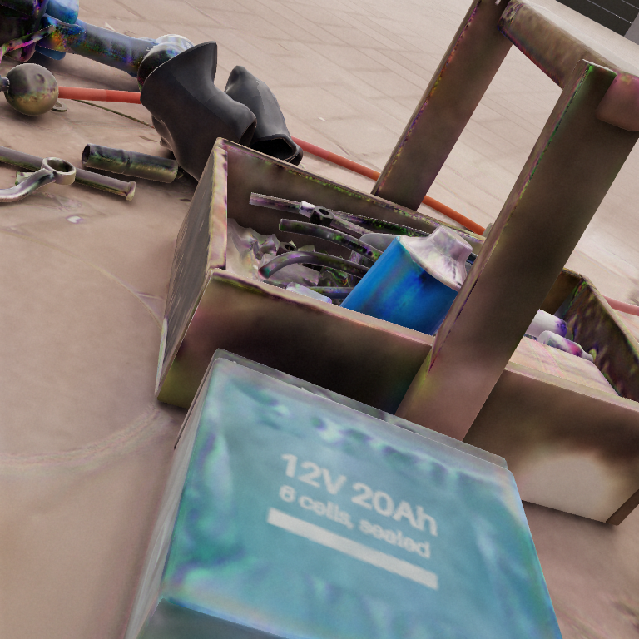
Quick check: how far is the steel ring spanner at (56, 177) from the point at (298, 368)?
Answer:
~27.6 cm
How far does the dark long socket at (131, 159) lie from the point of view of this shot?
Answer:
~68.2 cm
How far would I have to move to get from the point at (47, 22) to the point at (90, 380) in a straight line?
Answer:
~49.8 cm
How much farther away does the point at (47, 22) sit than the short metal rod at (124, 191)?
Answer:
~13.7 cm
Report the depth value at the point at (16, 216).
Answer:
~56.7 cm
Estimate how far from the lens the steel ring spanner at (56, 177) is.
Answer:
~59.7 cm
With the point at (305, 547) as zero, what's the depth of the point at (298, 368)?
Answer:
~13.9 cm
